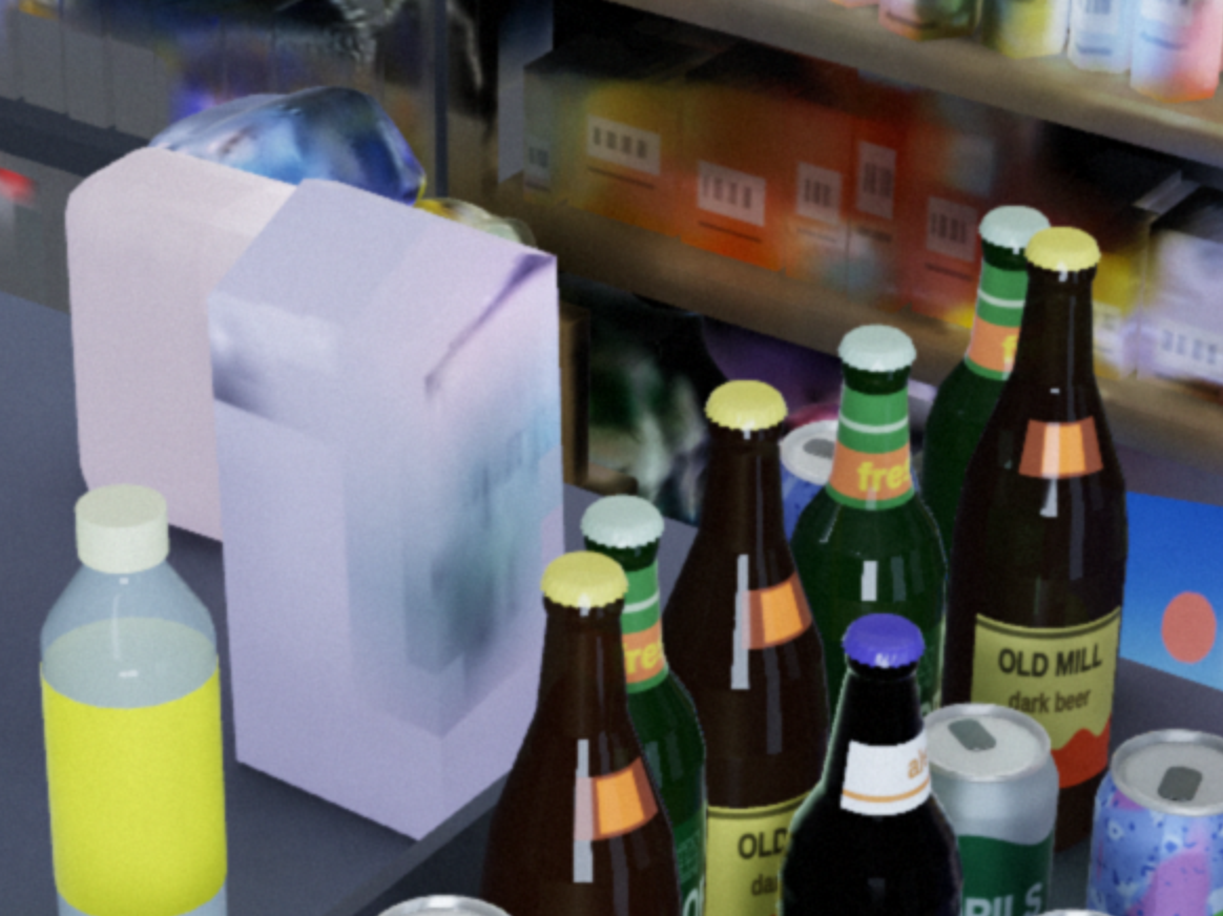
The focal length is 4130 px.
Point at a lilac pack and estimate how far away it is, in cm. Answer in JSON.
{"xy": [419, 427], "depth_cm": 170.6}
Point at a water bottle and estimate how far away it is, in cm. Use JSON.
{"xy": [143, 814], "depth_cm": 161.0}
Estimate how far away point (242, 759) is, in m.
1.874
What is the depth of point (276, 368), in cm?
174.3
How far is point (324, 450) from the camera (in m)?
1.748
